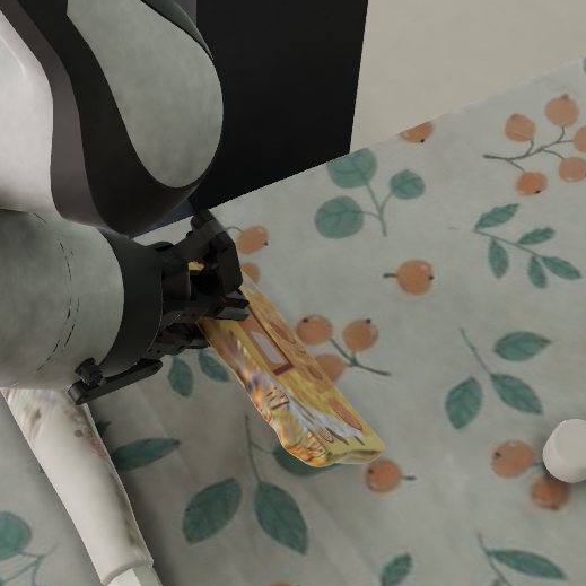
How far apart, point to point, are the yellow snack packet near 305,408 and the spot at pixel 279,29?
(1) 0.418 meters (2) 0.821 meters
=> (1)
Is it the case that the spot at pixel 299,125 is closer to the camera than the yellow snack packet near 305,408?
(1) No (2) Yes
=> (1)
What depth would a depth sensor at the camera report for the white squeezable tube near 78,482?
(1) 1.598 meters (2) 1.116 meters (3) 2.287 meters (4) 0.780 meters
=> (2)
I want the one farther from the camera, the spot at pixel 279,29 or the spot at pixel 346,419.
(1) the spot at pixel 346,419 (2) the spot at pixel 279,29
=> (2)
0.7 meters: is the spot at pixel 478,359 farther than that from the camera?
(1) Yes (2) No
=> (1)
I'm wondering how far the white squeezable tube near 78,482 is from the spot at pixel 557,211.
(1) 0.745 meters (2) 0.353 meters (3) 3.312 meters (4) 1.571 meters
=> (2)
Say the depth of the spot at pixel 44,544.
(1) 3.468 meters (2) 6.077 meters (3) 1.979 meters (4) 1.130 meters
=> (4)
